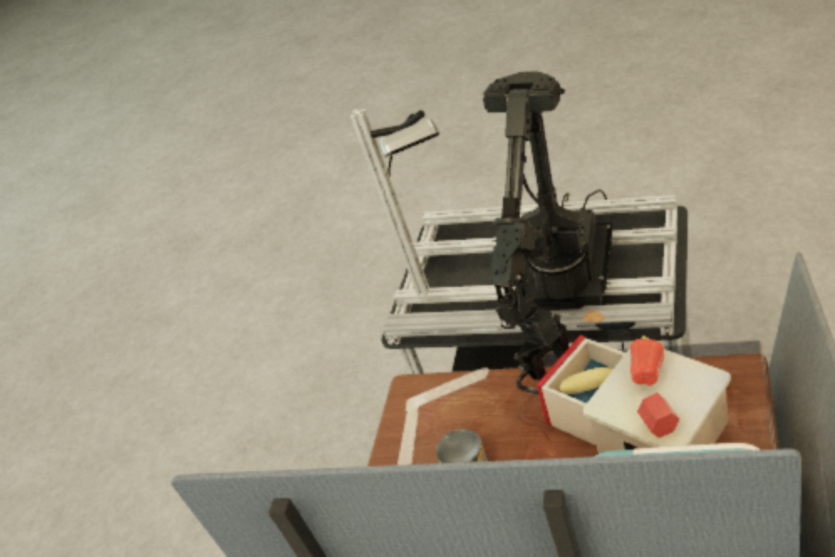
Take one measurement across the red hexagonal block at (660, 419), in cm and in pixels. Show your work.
True size ~ 5.3 cm
Opposite edges: (646, 397), (669, 432)
Size in the image = sqrt((669 - 646)**2 + (432 - 397)**2) = 42 px
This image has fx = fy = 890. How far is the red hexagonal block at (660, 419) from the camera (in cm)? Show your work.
Depth = focal length * true size / size in the image = 890 * 5.3 / 42 = 112.3 cm
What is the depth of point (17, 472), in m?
2.425
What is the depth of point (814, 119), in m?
2.945
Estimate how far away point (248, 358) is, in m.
2.594
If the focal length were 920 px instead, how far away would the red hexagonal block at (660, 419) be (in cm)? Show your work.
Depth = focal length * true size / size in the image = 920 * 5.3 / 42 = 116.1 cm
